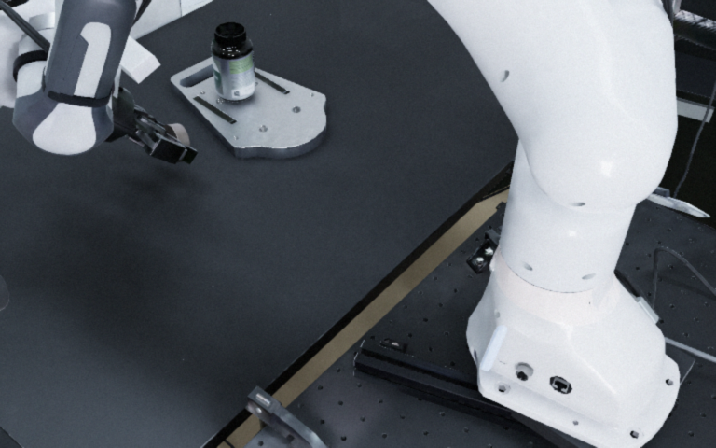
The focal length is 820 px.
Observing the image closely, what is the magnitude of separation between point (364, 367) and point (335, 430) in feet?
0.242

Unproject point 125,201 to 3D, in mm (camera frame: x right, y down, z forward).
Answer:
(-328, -32, 1155)

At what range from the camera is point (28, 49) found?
853 millimetres

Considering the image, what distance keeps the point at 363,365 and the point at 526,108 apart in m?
0.389

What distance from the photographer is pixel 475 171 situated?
1221 millimetres

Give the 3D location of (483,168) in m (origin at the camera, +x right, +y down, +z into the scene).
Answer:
(0.188, -0.083, 1.227)

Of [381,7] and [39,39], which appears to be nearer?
[39,39]

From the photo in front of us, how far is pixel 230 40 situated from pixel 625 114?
799mm

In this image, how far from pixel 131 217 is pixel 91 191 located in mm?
84

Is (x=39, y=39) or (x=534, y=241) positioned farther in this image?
(x=39, y=39)

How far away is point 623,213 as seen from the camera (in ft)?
2.315

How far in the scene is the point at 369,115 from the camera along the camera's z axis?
131.7 centimetres

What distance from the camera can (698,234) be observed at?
1065mm

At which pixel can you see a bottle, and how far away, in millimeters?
(226, 40), 1226 millimeters

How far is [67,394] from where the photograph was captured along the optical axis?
920 millimetres

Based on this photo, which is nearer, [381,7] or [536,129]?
[536,129]

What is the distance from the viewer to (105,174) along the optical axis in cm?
119.7

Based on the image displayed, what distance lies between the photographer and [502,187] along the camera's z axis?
2306mm
